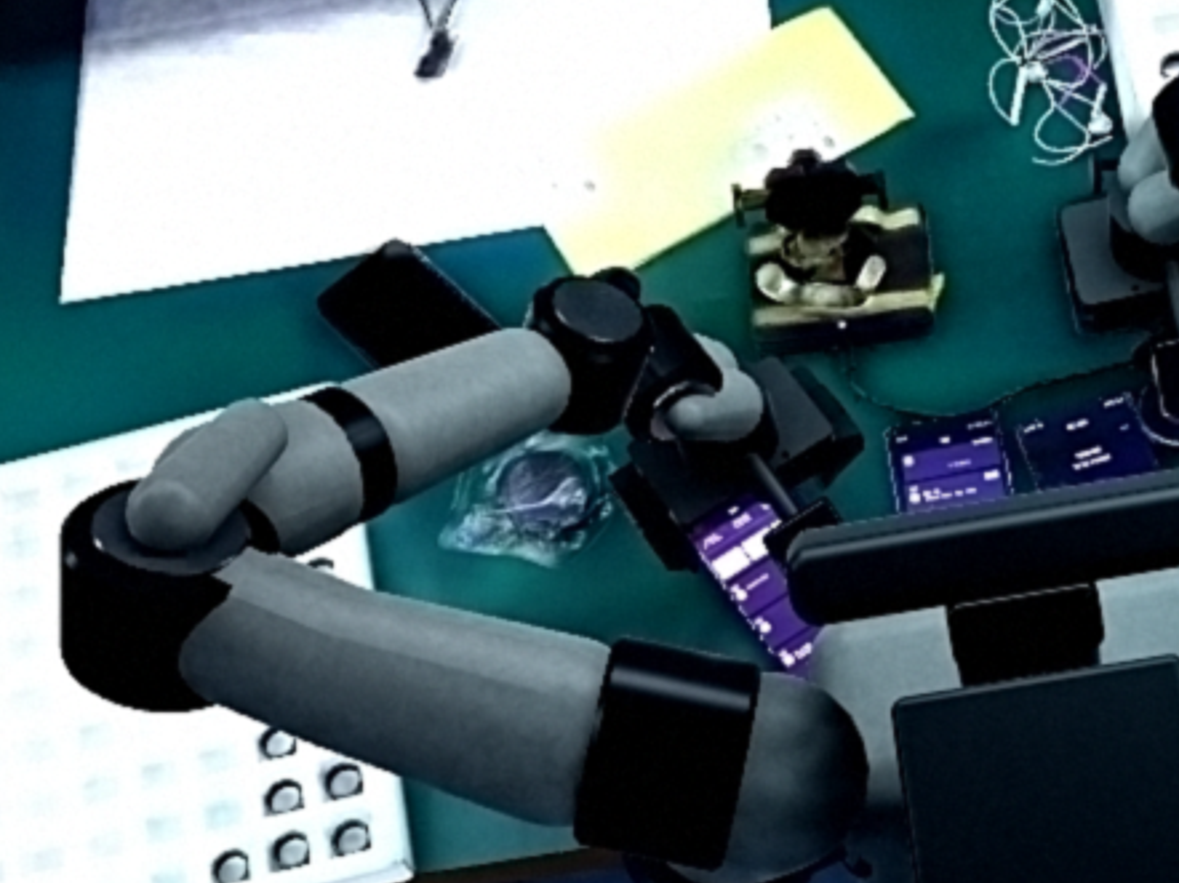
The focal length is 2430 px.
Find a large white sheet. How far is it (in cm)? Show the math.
Pixel: (193, 153)
Endpoints: (77, 117), (768, 4)
Apparent size = sqrt((768 - 77)**2 + (117 - 4)**2) = 700 px
Real size ~ 49.9 cm
Distance = focal length * real size / apparent size = 2430 * 49.9 / 700 = 173.2 cm
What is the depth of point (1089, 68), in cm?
161.0
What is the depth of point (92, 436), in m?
1.60
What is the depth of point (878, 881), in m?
1.12
